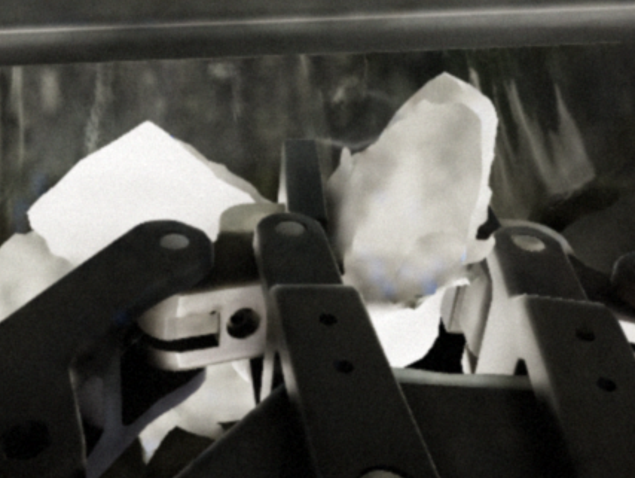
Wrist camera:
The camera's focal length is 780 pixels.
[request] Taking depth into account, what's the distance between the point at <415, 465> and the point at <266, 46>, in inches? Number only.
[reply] 6.1
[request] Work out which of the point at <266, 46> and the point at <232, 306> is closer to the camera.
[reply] point at <232, 306>
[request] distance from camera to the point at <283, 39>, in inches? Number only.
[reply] 8.2
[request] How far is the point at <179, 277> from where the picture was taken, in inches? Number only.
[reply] 4.4
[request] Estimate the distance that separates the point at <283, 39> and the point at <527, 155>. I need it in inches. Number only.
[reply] 12.5
